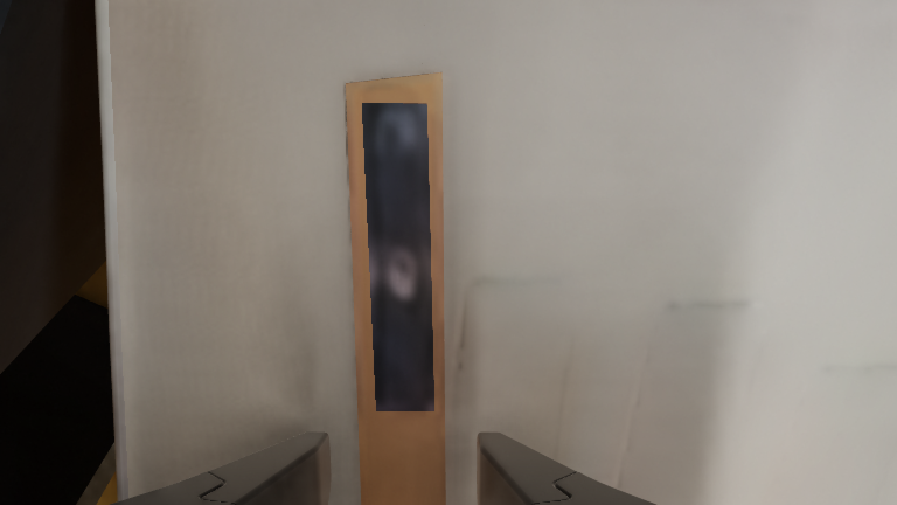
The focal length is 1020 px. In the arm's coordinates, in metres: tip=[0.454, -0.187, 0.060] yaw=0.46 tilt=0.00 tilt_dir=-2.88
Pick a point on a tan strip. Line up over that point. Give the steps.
Tan strip: pixel (386, 227)
Where the gripper would land: (405, 429)
Offset right in the picture: about -0.003 m
Offset up in the picture: about 0.038 m
Picture right, in the arm's axes = (cos(yaw), sin(yaw)) = (cos(0.46), sin(0.46)) = (0.896, 0.444)
Picture up, in the arm's axes = (-sin(yaw), cos(yaw)) = (-0.444, 0.896)
Move = offset right * picture right + offset up * picture up = -0.003 * (0.896, 0.444) + 0.038 * (-0.444, 0.896) = (-0.020, 0.033) m
Goal = tip + move = (0.454, -0.187) + (-0.020, 0.033) = (0.434, -0.154) m
Distance to move = sqrt((-0.020)^2 + 0.033^2) = 0.039 m
Already lined up (within 0.02 m)? 0.039 >= 0.02, so no
